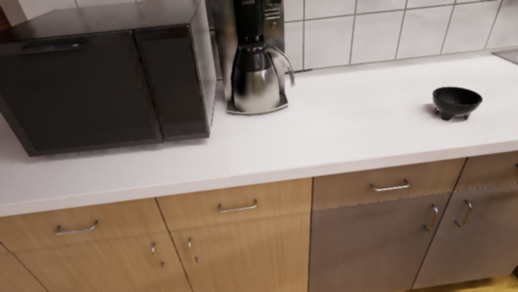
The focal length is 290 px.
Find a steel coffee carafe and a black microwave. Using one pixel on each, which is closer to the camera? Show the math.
Steel coffee carafe: at (261, 80), depth ~ 88.6 cm
Black microwave: at (138, 53), depth ~ 67.2 cm
Depths: 67.2 < 88.6
Closer to the camera: black microwave
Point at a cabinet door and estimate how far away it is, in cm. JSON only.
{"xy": [487, 222], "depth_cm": 99.0}
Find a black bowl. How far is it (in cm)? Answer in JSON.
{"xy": [445, 96], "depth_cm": 88.7}
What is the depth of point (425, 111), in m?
0.891
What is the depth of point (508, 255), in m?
1.132
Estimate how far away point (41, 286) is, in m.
0.926
